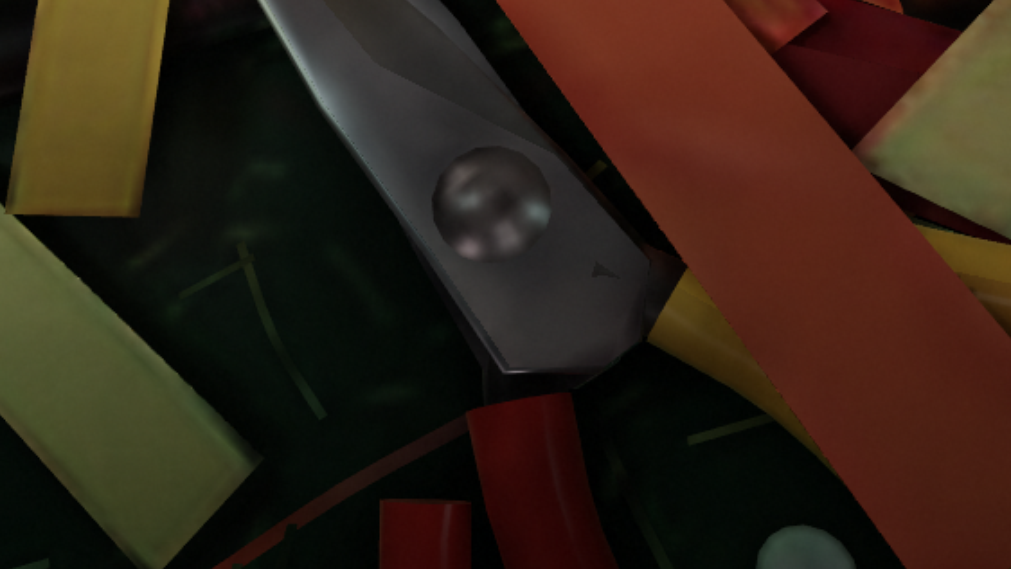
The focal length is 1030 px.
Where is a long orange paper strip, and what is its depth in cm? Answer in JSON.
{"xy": [752, 139], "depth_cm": 10.5}
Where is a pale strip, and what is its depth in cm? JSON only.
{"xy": [117, 418], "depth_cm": 12.4}
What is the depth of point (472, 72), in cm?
11.8
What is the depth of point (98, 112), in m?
0.13
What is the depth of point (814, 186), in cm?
10.2
